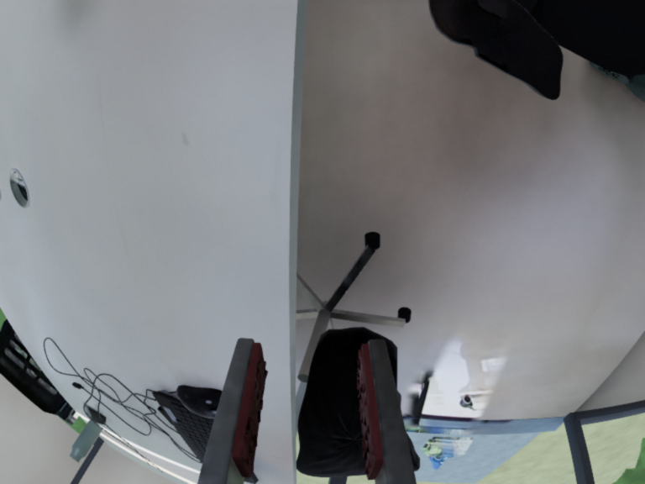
| depth to the grey-green water bottle located at (82,447) | 83 centimetres |
| estimated 3D distance, pixel (333,304) to the grey-green water bottle located at (82,447) | 118 centimetres |
| farther from viewpoint pixel (377,334) vs pixel (574,16) | pixel (377,334) |
| pixel (333,304) depth value | 112 centimetres |
| range pixel (377,334) to pixel (305,450) | 64 centimetres |
